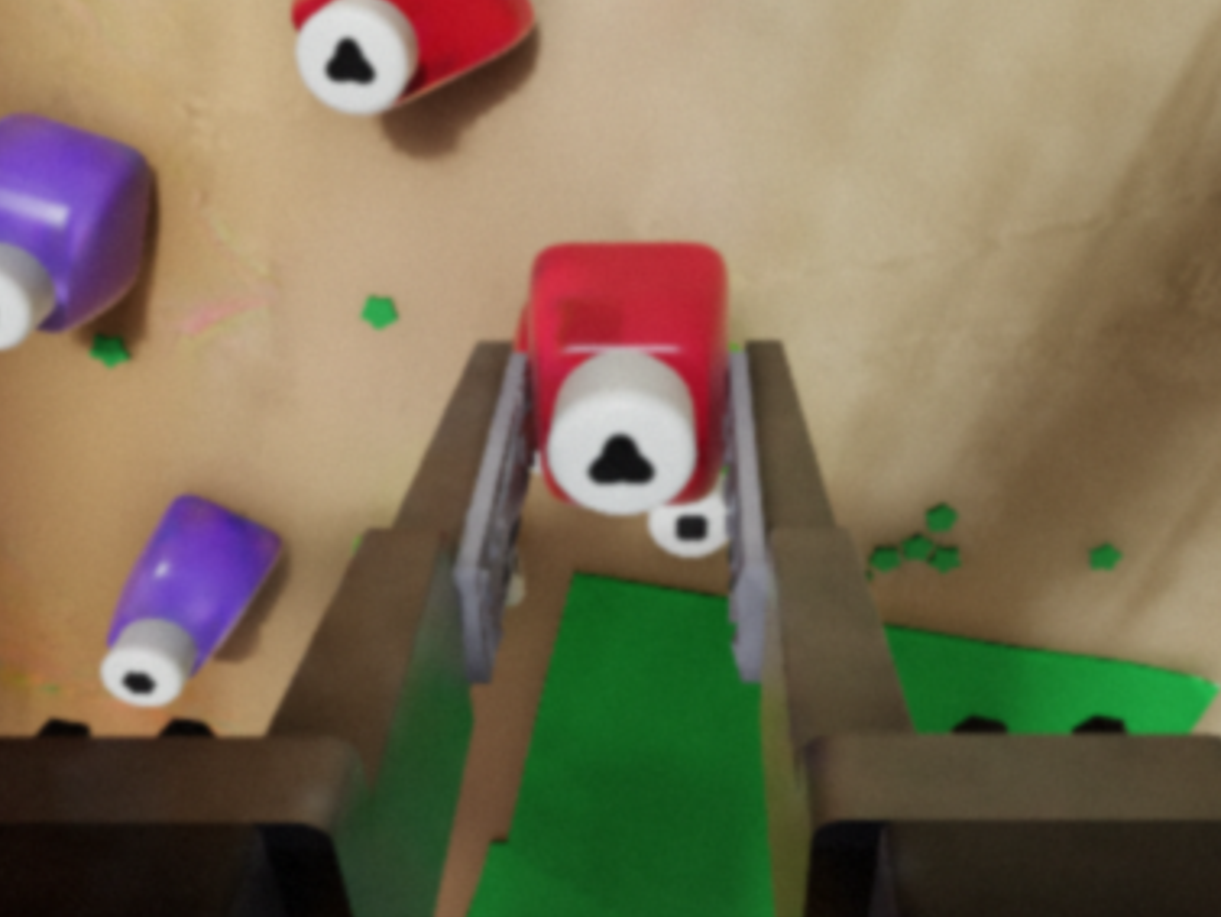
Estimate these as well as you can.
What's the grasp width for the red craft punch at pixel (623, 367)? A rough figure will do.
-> 2 centimeters.
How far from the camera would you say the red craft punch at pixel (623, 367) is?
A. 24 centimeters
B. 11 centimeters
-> B
